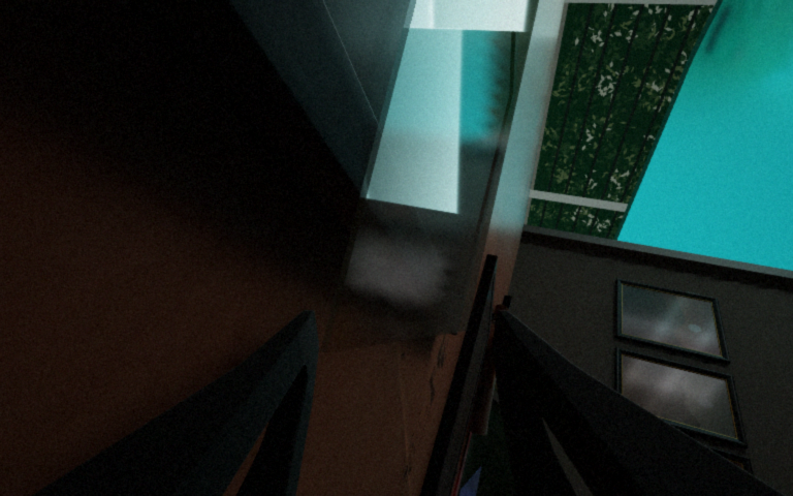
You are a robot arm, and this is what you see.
Is the clear glass sheet near (427, 188) still farther away than 31 millimetres along the line the tool tip is pointing?
A: Yes B: No
Answer: A
Is the point at (315, 266) right of the gripper or left of it?
A: left B: right
Answer: A
In the approach direction, what's the distance between the fingertips and the point at (378, 420)?
A: 39 millimetres B: 60 millimetres
Answer: B
The gripper needs to line up with the clear glass sheet near (427, 188); what side-to-side move does that take in mm?
Answer: right 9 millimetres
